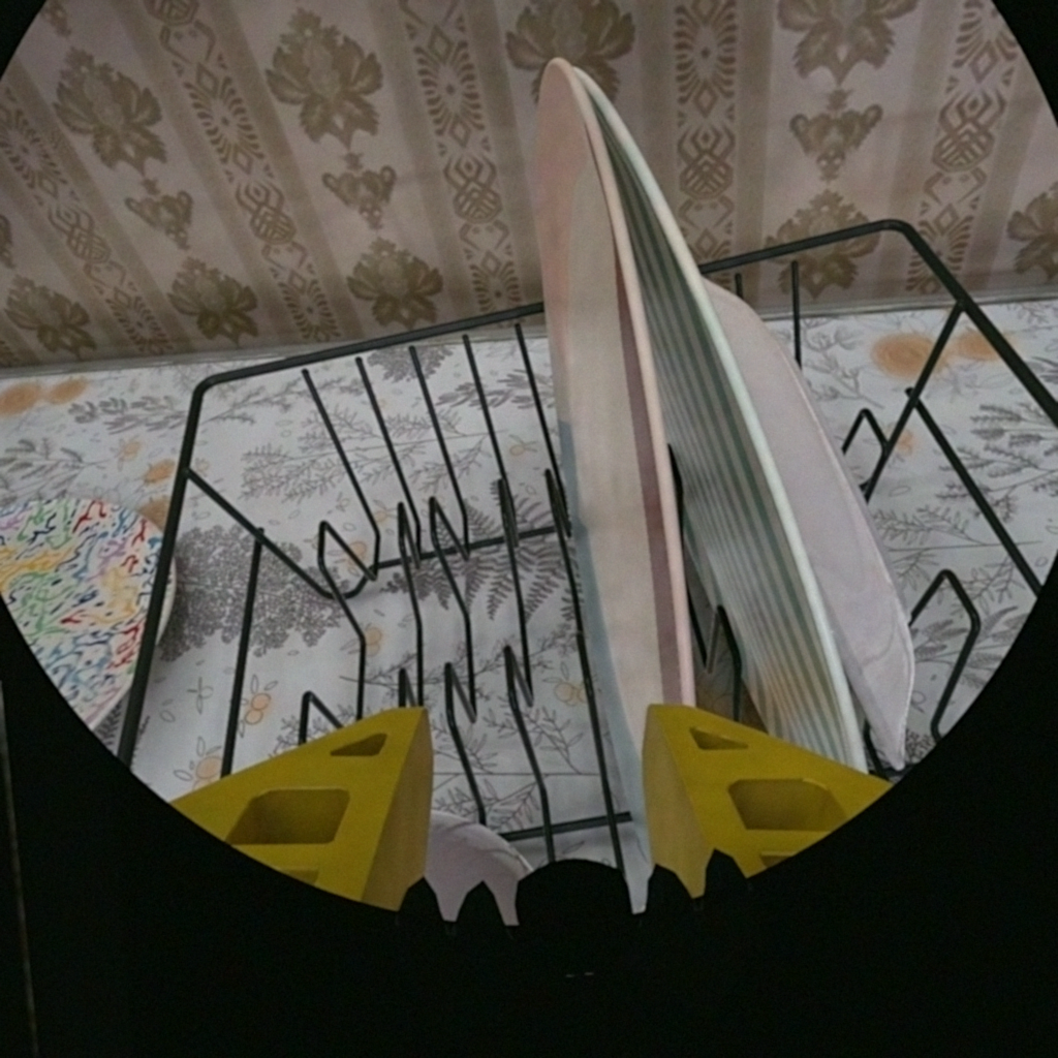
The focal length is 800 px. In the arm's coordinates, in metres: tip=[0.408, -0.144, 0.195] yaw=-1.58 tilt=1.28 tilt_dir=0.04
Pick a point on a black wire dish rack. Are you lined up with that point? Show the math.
Black wire dish rack: at (154, 603)
Going straight down, the gripper lands at: (631, 966)
Error right in the image ≈ -0.161 m
Error up in the image ≈ 0.114 m
Image right, in the arm's axes = (cos(yaw), sin(yaw)) = (cos(-1.58), sin(-1.58)) = (-0.009, -1.000)
Image up, in the arm's axes = (-sin(yaw), cos(yaw)) = (1.000, -0.009)
Move = error right × image right + error up × image up = -0.161 × (-0.009, -1.000) + 0.114 × (1.000, -0.009) = (0.115, 0.160) m
Goal = tip + move = (0.408, -0.144) + (0.115, 0.160) = (0.523, 0.016) m
Length of the move = √(0.115² + 0.160²) = 0.197 m
Lined up (within 0.02 m)? 0.197 ≥ 0.02, so no
